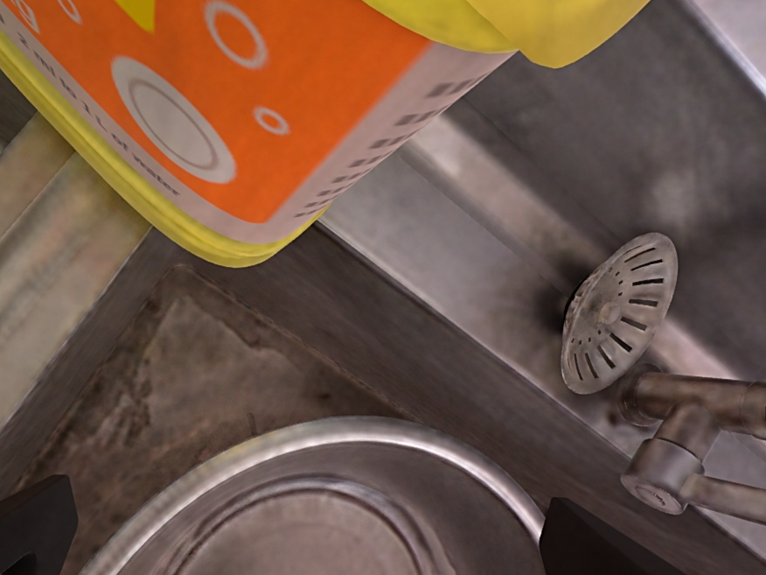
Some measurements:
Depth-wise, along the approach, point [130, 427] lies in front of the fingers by two hundred twenty-nine millimetres.
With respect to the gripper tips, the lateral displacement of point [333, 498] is six millimetres right.
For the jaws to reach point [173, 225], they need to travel forty-seven millimetres left, forty-one millimetres up and seventy-eight millimetres forward.
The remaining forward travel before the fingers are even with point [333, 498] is two hundred forty-four millimetres.
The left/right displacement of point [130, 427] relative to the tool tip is one hundred forty-eight millimetres left.
